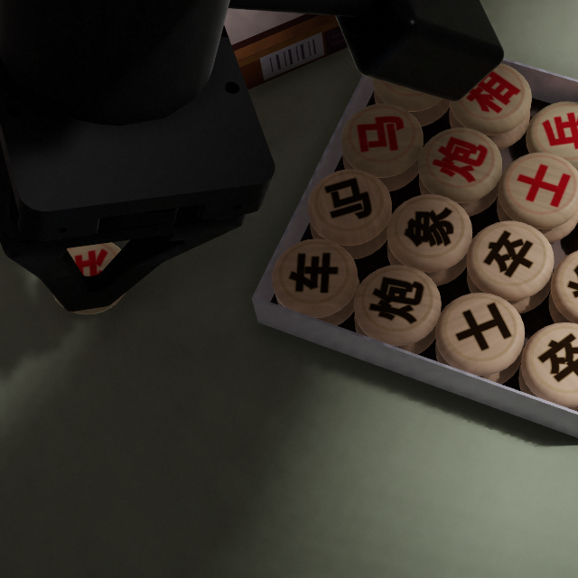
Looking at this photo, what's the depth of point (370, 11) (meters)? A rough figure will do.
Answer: 0.39m
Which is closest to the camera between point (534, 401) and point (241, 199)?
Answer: point (241, 199)
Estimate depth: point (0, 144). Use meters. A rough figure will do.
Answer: 0.38m
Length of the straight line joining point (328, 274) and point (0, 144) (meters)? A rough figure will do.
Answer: 0.12m
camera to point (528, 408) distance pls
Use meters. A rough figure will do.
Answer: 0.43m
